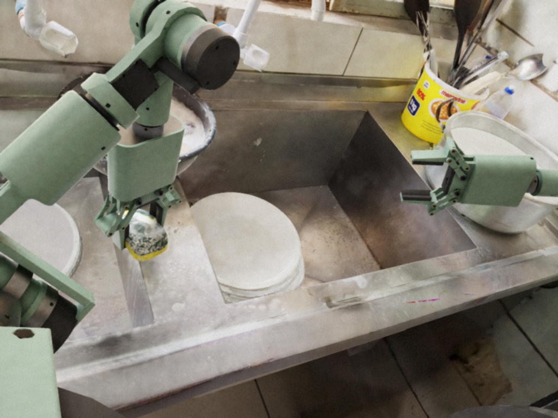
distance from camera to the black serving spoon at [466, 17]?
A. 46.1 inches
B. 29.6 inches
Answer: A
delta depth the clear bottle at [503, 101] vs the white tap knob at [50, 37]?
A. 29.6 inches
B. 18.4 inches
Answer: B
what depth is the point at [163, 12] at
A. 22.6 inches
B. 15.7 inches
C. 10.9 inches
Answer: B
Could you estimate how far the steel spoon at [526, 64] is from the camera?
A. 45.4 inches
B. 96.8 inches
C. 21.3 inches
Answer: A
Distance, the white tap knob at [50, 37] to the black serving spoon at [466, 17]?
A. 40.7 inches
B. 79.2 inches
Answer: A
What's the as-the-crow-flies distance from the steel spoon at [526, 64] to the clear bottle at [503, 101]?
A. 2.1 inches
B. 5.1 inches
C. 3.3 inches
Answer: B
For the log: distance between the point at [163, 12] and the metal sink at [140, 313]?
A. 19.2 inches
B. 38.3 inches
Answer: A
